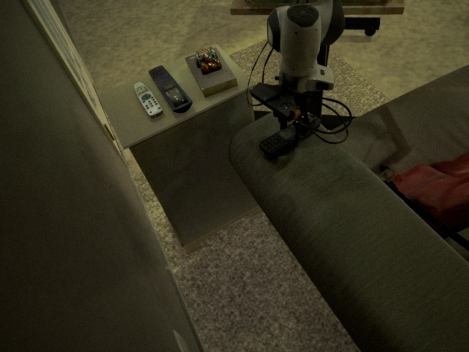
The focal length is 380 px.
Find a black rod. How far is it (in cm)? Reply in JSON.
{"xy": [430, 219], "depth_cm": 97.8}
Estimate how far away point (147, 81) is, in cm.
118.1
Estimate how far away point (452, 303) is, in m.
0.728
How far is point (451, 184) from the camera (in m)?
1.081
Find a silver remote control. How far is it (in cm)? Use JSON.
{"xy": [143, 92], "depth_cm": 112.0}
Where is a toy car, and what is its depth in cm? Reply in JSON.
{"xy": [205, 64], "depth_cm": 108.9}
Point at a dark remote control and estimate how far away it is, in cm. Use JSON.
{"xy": [283, 136], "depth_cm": 103.3}
